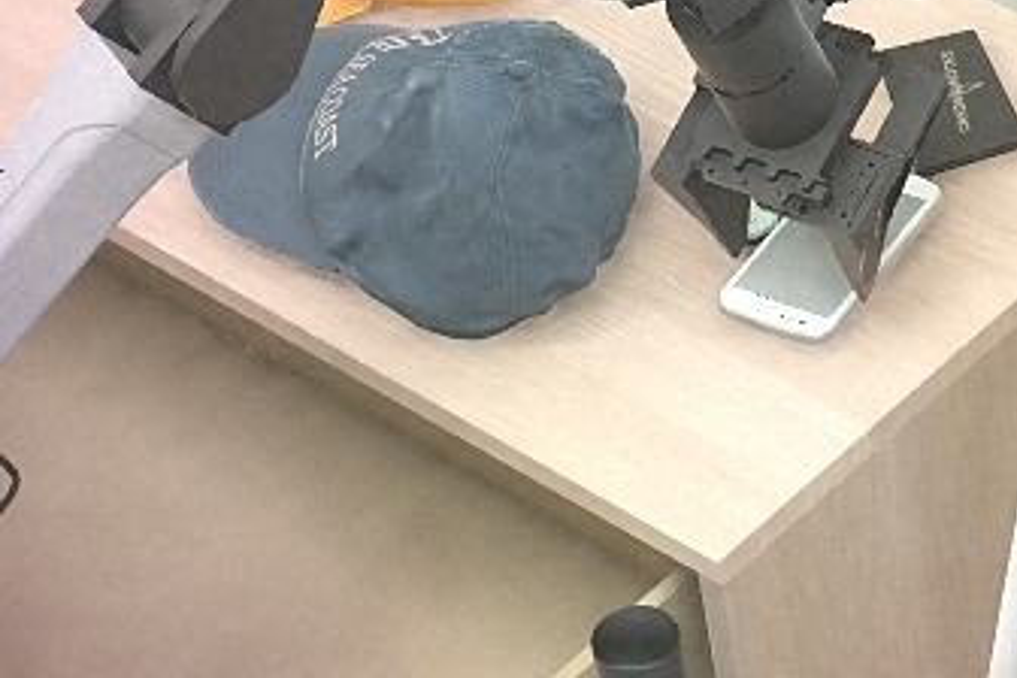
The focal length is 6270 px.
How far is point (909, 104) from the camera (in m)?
3.126
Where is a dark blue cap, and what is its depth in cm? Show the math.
Position in the image: (516, 192)
Endpoints: (360, 286), (497, 18)
Size in the image = √((497 − 360)² + (286 − 18)²) = 301 px
Real size ≈ 16.0 cm
Distance = focal length × real size / size in the image = 6270 × 16.0 / 301 = 333.3 cm
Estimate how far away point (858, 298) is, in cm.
316.6
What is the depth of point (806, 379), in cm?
316.9
